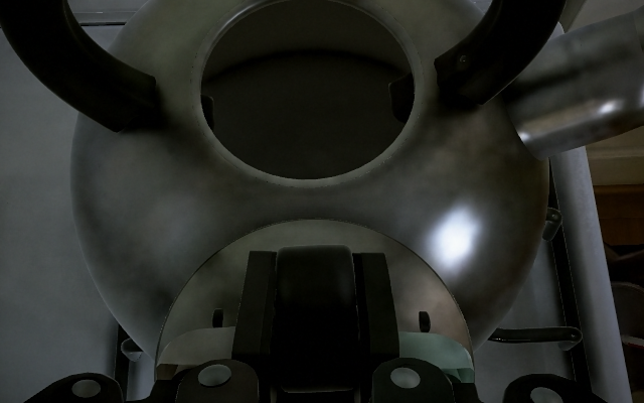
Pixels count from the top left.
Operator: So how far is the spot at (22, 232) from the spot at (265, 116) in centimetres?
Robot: 14.1
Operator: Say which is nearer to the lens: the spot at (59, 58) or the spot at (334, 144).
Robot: spot at (59, 58)
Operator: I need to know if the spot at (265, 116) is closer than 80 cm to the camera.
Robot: Yes
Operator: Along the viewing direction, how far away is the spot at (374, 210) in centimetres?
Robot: 19.9
